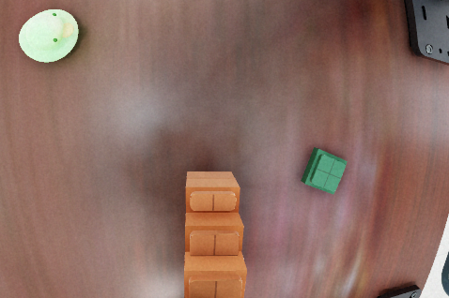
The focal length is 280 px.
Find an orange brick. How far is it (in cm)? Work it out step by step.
Position in the image: (227, 275)
Opposite edges: (184, 284), (245, 284)
Span in pixels = 245 - 184 = 61 px
Physical span ≈ 3.1 cm
Distance from the camera = focal length * physical span / span in pixels = 280 * 3.1 / 61 = 14.2 cm
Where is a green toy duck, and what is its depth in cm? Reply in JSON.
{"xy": [57, 35], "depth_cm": 15.8}
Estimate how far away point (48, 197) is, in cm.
23.4
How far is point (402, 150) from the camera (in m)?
0.213
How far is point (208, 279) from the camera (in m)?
0.129
